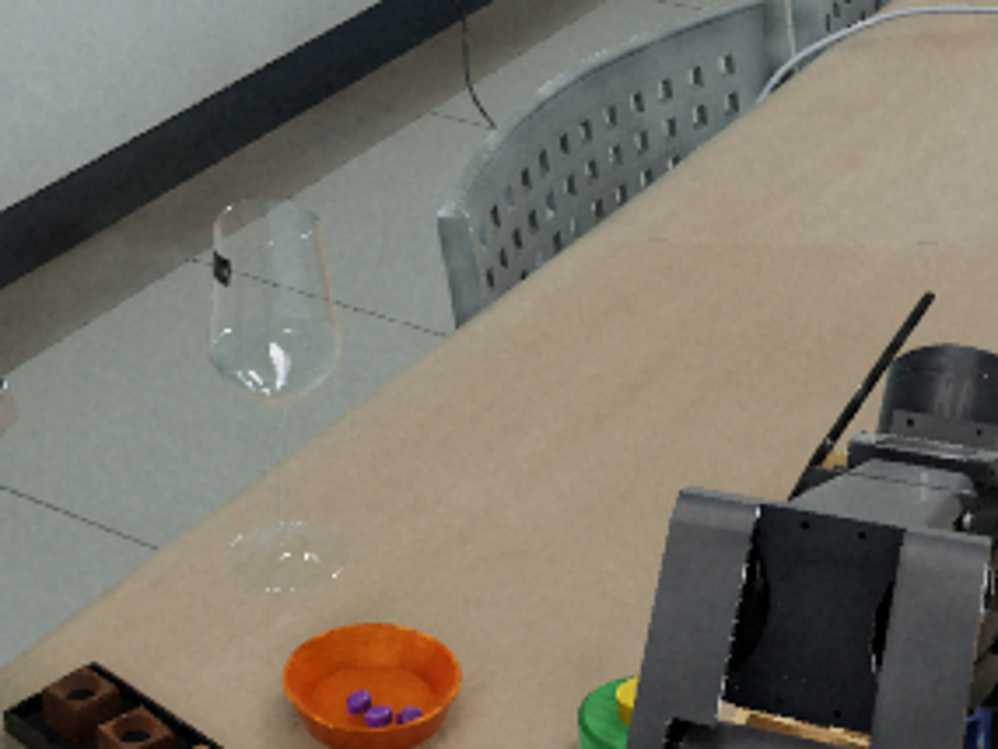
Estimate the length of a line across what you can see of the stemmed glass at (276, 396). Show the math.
Actual span ≈ 23.4 cm
Edge pixels: (269, 199), (283, 594)
Span in the image = √((283 − 269)² + (594 − 199)²) = 395 px
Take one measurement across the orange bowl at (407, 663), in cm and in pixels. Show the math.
Actual span ≈ 9.3 cm
Edge pixels: (283, 689), (457, 689)
Span in the image = 457 − 283 = 174 px
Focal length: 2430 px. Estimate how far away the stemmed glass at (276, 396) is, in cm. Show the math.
Distance from the camera = focal length × actual span ÷ span in the image = 2430 × 23.4 ÷ 395 = 144.0 cm
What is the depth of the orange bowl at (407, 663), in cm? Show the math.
Distance from the camera = focal length × actual span ÷ span in the image = 2430 × 9.3 ÷ 174 = 129.9 cm
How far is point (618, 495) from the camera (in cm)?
148.0
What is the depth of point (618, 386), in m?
1.596
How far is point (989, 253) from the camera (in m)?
1.724
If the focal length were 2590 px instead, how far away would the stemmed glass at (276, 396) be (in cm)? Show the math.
Distance from the camera = focal length × actual span ÷ span in the image = 2590 × 23.4 ÷ 395 = 153.4 cm
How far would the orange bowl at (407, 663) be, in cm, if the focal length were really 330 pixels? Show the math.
Distance from the camera = focal length × actual span ÷ span in the image = 330 × 9.3 ÷ 174 = 17.6 cm
